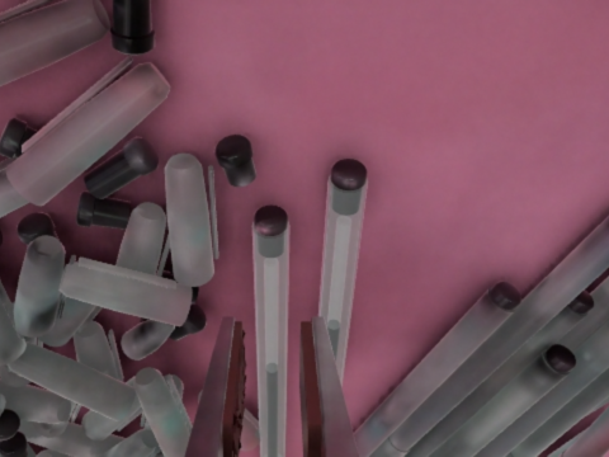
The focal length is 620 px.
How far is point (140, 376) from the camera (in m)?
0.183
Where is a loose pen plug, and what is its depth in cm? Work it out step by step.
Pixel: (121, 166)
Endpoints: (88, 190), (153, 147)
Apparent size = sqrt((153 - 88)^2 + (190 - 147)^2) = 78 px
Physical size: about 1.8 cm
Depth = focal length * physical size / apparent size = 620 * 1.8 / 78 = 14.3 cm
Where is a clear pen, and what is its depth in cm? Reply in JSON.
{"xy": [272, 272], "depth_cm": 16.2}
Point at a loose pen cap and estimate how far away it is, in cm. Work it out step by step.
Pixel: (117, 112)
Endpoints: (15, 189), (158, 69)
Apparent size = sqrt((158 - 15)^2 + (189 - 69)^2) = 187 px
Physical size: about 3.8 cm
Depth = focal length * physical size / apparent size = 620 * 3.8 / 187 = 12.6 cm
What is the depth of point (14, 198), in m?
0.141
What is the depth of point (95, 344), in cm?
17.9
